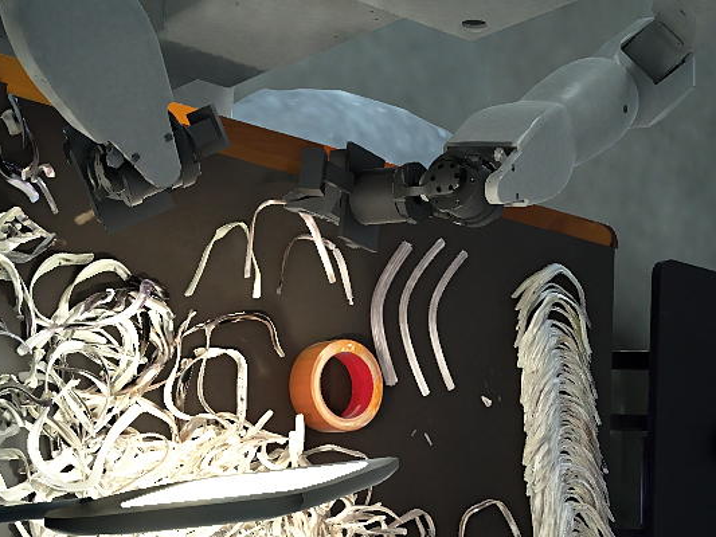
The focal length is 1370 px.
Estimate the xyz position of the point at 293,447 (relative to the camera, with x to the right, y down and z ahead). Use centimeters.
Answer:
(-6.9, 19.1, 145.1)

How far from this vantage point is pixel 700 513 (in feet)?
6.31

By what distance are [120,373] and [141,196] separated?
0.35 metres

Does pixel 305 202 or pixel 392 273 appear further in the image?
pixel 392 273

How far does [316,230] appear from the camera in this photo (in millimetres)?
1495

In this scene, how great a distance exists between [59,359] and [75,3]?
1.514ft

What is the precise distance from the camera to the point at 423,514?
1.62 meters

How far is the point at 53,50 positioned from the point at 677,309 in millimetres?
1190

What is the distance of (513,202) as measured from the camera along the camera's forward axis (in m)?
1.38

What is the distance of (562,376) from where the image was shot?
1.76 m

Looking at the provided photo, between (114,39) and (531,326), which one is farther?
(531,326)

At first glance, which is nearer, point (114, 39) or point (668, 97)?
point (114, 39)

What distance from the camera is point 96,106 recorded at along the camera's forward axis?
1020mm

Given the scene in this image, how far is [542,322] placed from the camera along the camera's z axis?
175.6cm

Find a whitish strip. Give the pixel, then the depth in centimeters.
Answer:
(317, 238), 149.6 centimeters

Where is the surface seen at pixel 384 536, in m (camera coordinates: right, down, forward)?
(0.029, 0.293, 1.496)

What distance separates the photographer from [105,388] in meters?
1.34

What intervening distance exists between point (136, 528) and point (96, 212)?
14.55 inches
